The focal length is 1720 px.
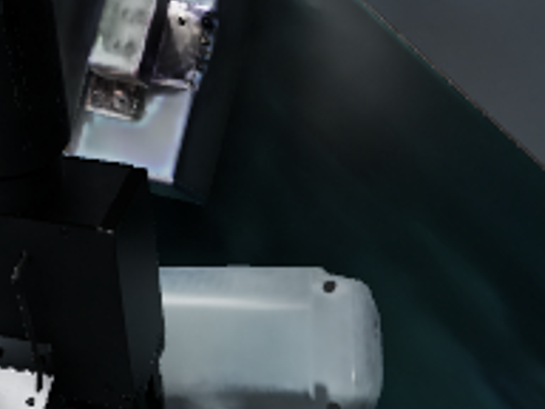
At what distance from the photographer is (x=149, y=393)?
0.710 metres

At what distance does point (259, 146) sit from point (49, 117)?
0.848 ft

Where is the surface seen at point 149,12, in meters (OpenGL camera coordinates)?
(-0.056, 0.087, -0.777)

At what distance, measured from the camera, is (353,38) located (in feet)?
2.809

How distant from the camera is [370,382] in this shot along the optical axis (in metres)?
0.745

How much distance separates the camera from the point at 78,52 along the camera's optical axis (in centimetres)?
78.9

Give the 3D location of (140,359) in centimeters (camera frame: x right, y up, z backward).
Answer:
(-5.2, -6.1, -67.7)

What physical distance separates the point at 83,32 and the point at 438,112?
17.8 centimetres

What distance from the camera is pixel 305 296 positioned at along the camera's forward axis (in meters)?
0.745

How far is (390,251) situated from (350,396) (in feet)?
0.389

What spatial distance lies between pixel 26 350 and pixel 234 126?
0.227 m

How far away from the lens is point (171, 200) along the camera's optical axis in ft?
2.840

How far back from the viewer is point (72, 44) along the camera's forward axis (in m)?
0.780

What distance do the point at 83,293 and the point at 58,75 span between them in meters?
0.088

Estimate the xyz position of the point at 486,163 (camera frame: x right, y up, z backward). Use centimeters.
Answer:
(10.2, 2.0, -83.4)

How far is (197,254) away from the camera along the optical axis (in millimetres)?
859

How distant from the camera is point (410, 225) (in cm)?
83.8
